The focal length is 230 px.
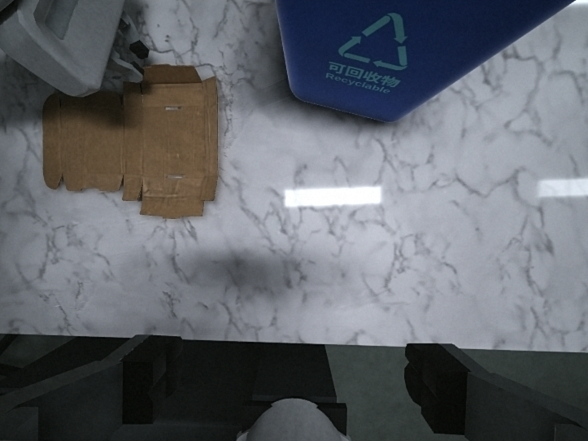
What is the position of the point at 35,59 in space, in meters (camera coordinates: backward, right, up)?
(-0.219, -0.247, 0.153)

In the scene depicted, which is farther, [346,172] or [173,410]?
[173,410]

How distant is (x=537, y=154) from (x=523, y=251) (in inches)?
6.02

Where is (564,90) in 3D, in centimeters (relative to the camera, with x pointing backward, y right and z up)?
(-36.4, 41.7, 20.0)

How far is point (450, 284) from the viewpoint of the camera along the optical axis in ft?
1.233

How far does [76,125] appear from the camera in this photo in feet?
1.178

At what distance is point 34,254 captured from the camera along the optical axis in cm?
37.3

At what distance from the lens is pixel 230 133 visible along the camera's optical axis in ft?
1.200

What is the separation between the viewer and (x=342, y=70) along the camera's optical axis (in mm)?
261

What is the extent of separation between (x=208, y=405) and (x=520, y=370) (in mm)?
1467

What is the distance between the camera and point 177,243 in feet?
1.222

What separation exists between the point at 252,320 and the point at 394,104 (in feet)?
1.243

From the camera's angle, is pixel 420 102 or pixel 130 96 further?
pixel 130 96

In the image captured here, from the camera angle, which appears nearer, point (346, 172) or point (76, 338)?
point (346, 172)

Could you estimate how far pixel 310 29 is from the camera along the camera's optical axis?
0.701 ft

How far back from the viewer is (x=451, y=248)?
374mm

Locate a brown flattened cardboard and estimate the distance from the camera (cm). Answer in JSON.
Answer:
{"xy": [125, 136], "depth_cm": 36.1}

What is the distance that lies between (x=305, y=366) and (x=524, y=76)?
24.30 inches
